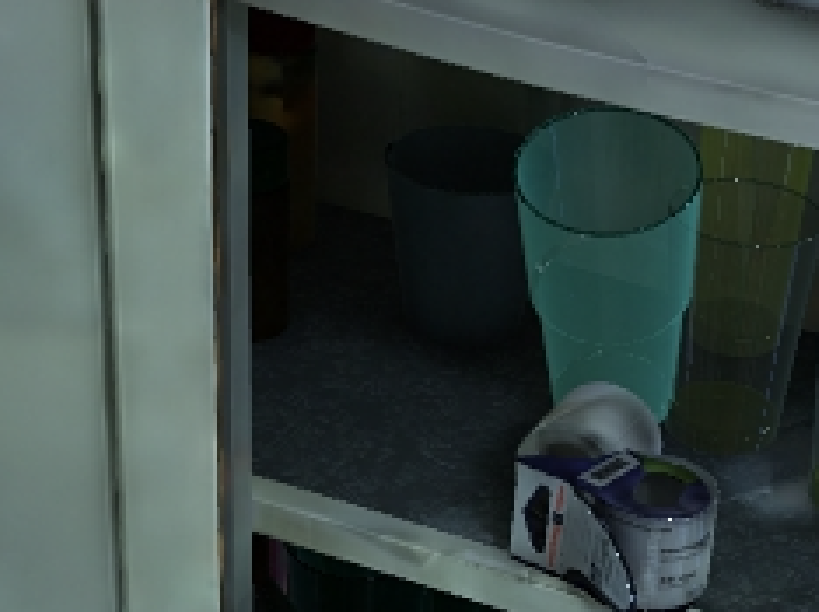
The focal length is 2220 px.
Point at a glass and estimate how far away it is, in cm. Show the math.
Location: (729, 393)
Endpoints: (725, 454), (766, 182)
Size in pixels = sqrt((766 - 725)**2 + (454 - 182)**2) = 275 px
True size ~ 14.2 cm
Depth = focal length * true size / size in pixels = 2220 * 14.2 / 275 = 114.6 cm
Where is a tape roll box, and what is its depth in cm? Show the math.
Location: (607, 547)
Endpoints: (511, 528), (713, 539)
Size in pixels = sqrt((713 - 511)**2 + (539 - 528)**2) = 202 px
True size ~ 9.8 cm
Depth = focal length * true size / size in pixels = 2220 * 9.8 / 202 = 107.7 cm
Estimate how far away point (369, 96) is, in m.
1.31
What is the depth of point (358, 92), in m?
1.31
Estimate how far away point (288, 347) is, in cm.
119.4
